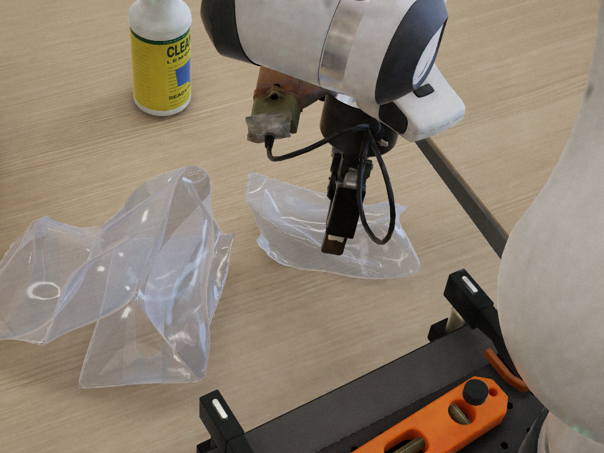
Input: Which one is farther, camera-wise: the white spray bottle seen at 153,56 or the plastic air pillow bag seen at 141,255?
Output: The white spray bottle
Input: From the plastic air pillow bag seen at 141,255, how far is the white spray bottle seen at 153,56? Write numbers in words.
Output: Thirty-one centimetres
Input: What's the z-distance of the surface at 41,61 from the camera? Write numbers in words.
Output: One hundred twenty-two centimetres
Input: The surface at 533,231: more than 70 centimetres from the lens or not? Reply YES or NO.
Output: NO
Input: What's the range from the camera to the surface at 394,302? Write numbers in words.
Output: One hundred two centimetres
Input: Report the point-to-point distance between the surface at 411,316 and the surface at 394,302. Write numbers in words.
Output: Two centimetres
